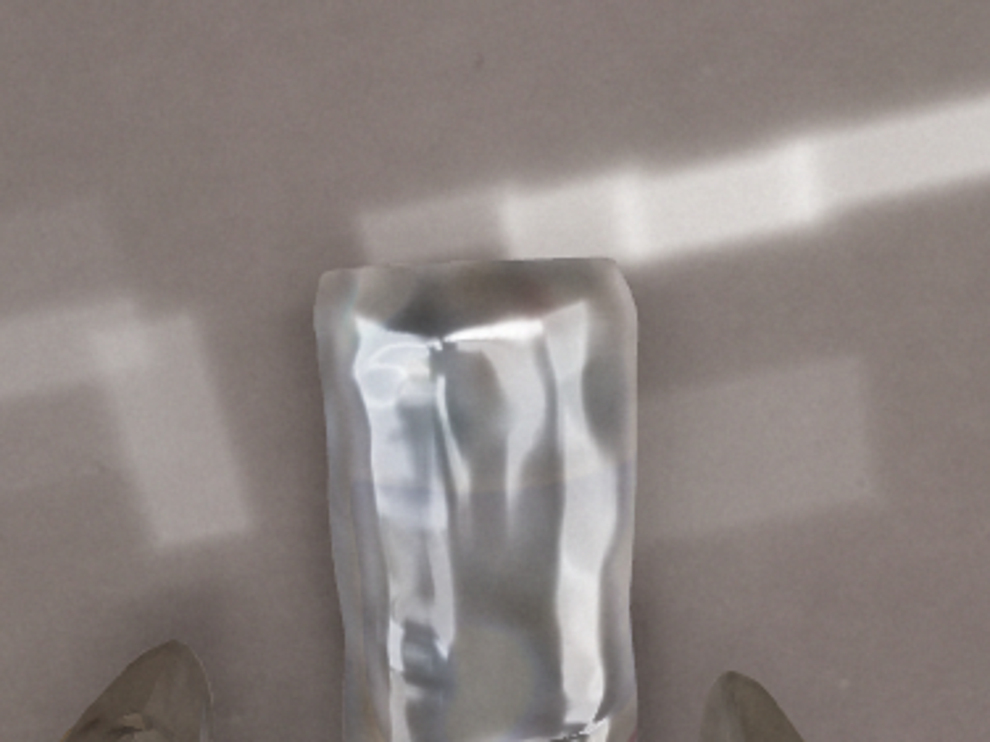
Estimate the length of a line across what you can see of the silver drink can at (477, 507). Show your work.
Physical span ≈ 4.8 cm
Edges: (329, 507), (634, 507)
Span in the image = 634 - 329 = 305 px
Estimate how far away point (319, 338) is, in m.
0.089
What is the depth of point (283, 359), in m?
0.127
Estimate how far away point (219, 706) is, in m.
0.139
